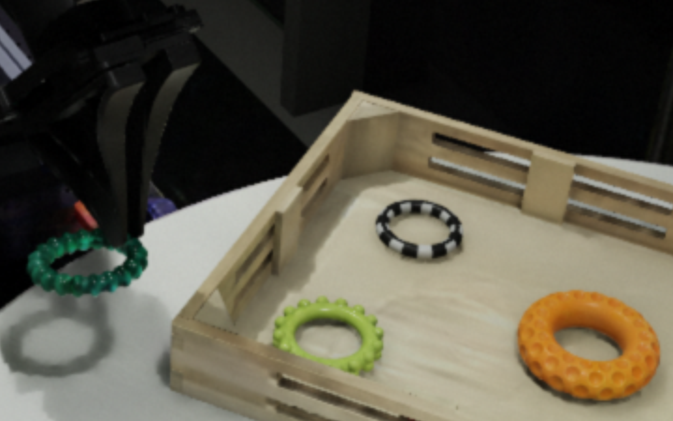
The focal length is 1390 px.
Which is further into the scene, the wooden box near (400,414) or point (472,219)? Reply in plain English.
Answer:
Looks like point (472,219).
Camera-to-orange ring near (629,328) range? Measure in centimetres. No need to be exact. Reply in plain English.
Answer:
The camera is 86 cm from the orange ring near (629,328).
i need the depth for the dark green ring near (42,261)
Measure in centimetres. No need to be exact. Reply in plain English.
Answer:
It's roughly 76 cm from the lens.
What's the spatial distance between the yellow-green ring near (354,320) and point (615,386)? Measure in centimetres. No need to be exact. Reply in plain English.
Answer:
Roughly 17 cm.
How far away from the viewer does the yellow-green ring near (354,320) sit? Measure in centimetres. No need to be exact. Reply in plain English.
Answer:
The yellow-green ring near (354,320) sits about 87 cm away.
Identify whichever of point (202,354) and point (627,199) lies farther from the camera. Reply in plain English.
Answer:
Point (627,199) is more distant.
